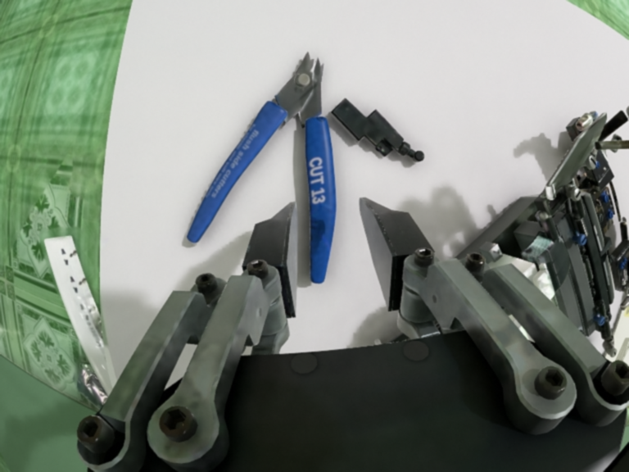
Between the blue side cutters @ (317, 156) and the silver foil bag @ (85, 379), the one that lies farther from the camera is the silver foil bag.
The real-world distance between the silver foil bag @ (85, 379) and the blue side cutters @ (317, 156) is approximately 25.5 in.
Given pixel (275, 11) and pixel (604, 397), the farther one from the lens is pixel (275, 11).
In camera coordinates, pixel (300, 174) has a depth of 6.8 in.
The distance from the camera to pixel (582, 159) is 3.9 in.
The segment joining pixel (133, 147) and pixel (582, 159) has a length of 9.8 in.
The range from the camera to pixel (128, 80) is 6.5 in.
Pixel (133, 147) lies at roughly 6.7 in from the camera.
